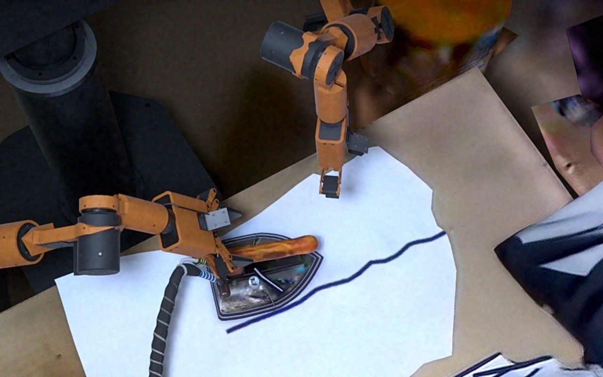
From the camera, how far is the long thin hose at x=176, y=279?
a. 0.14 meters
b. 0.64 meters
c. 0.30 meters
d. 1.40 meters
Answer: d
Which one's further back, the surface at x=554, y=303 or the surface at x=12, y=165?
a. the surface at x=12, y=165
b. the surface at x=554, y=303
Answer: a
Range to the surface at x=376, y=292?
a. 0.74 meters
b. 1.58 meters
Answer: b
